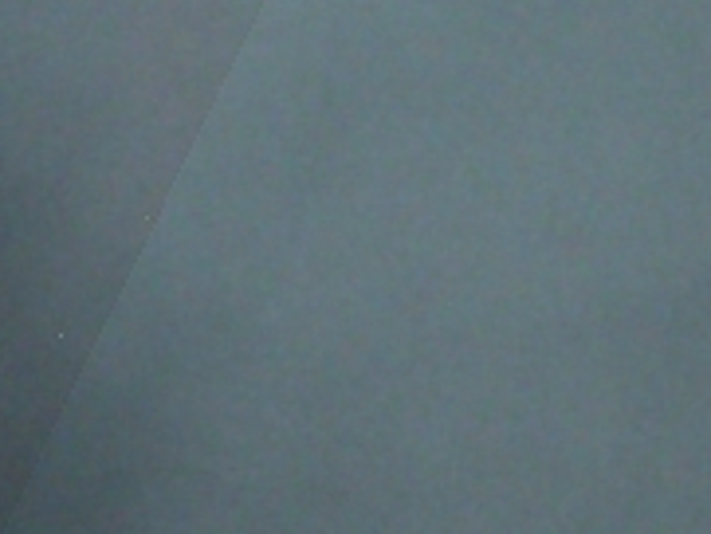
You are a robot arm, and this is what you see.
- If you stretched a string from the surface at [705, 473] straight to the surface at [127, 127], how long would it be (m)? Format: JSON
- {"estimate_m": 0.311}
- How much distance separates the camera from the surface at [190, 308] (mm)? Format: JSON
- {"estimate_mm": 488}
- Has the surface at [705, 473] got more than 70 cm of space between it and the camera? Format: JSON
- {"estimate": false}
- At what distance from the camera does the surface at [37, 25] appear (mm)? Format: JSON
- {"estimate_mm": 487}
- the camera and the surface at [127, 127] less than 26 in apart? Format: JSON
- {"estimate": true}
